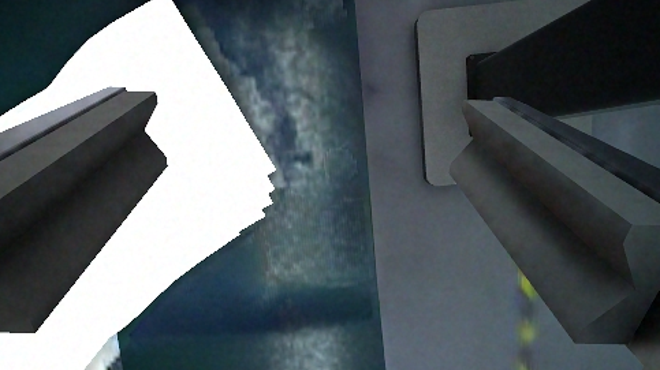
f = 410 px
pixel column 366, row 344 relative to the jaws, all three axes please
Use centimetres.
5 centimeters to the right, 22 centimeters down, 13 centimeters forward
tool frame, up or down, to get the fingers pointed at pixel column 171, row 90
Down
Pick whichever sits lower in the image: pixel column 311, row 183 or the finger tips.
Pixel column 311, row 183
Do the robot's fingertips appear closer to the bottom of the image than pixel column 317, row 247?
No
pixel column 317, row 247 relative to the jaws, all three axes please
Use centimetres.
1 centimeter to the right, 15 centimeters down, 16 centimeters forward
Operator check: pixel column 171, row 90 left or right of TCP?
Left
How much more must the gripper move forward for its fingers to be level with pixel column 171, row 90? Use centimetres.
About 18 centimeters
